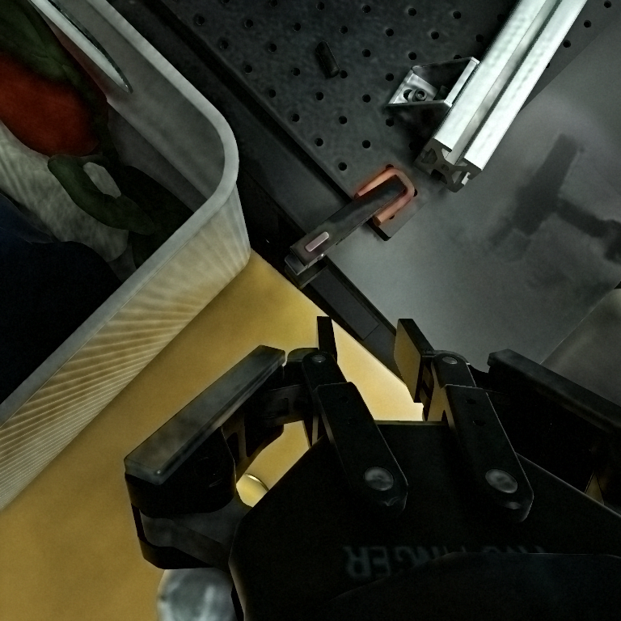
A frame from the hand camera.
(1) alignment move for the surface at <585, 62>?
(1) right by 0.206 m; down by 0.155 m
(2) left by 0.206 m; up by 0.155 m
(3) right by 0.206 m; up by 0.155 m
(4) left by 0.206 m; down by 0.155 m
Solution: 3
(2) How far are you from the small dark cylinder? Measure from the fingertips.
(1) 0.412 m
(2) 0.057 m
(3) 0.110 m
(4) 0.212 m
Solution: 4
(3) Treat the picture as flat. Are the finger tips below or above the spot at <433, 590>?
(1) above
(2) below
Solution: 1
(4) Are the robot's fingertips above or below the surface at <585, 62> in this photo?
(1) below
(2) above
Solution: 1
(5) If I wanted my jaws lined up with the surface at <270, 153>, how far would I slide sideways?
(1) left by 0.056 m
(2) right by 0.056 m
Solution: 1
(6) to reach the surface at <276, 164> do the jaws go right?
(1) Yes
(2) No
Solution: 2
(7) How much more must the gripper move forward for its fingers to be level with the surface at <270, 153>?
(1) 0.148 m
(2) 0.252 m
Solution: 1
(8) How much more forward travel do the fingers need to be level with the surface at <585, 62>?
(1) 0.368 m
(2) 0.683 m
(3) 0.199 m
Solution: 3
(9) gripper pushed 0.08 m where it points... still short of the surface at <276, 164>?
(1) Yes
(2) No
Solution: 1
